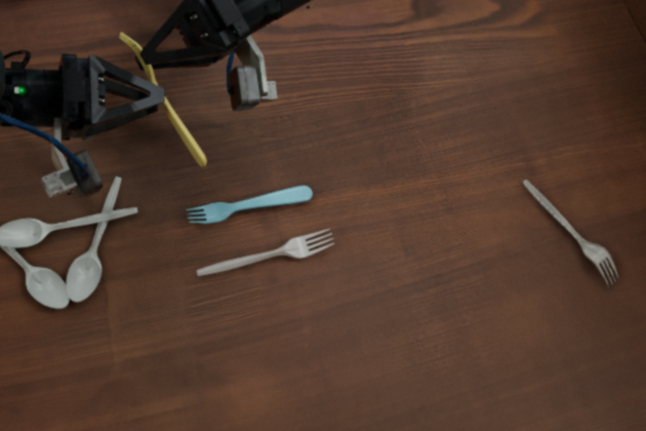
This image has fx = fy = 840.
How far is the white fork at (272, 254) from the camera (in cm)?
99.5
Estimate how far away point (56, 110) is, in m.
0.808
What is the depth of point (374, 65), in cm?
113.3
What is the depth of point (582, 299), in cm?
103.6
